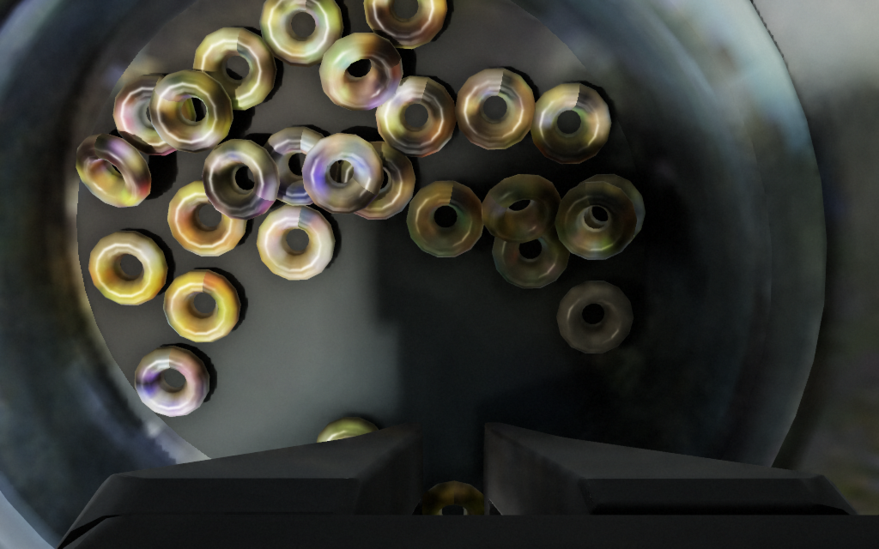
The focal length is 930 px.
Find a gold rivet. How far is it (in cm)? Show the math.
Location: (112, 255)
Edge pixels: (101, 238), (154, 296)
Size in the image = √((154 - 101)² + (296 - 238)²) = 79 px
Real size ≈ 1.1 cm
Distance = focal length · real size / size in the image = 930 · 1.1 / 79 = 12.9 cm
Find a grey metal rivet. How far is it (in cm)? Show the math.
Location: (620, 310)
Edge pixels: (556, 316), (633, 316)
Size in the image = 633 - 556 = 77 px
Real size ≈ 1.1 cm
Distance = focal length · real size / size in the image = 930 · 1.1 / 77 = 13.3 cm
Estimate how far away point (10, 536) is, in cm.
12.4
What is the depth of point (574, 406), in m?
0.145
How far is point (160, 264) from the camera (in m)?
0.136
